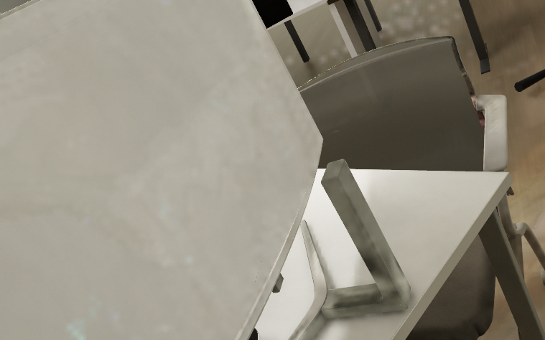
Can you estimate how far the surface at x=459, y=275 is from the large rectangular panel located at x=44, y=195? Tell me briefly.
Estimated: 861 mm.

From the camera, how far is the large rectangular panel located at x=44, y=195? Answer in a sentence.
The depth is 427 mm.

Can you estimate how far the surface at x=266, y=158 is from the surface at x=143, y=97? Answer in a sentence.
They're about 199 mm apart.

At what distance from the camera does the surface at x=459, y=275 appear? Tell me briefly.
1050 mm.

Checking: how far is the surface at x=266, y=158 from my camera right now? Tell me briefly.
Somewhere near 683 mm.

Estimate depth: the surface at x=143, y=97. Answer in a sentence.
It's 538 mm away.

